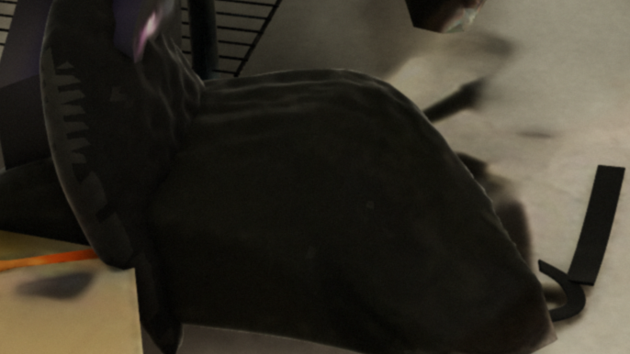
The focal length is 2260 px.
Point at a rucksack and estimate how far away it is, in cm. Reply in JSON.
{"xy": [240, 221], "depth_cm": 179.9}
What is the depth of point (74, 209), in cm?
181.0
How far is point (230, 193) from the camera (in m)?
1.812
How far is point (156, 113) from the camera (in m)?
1.839
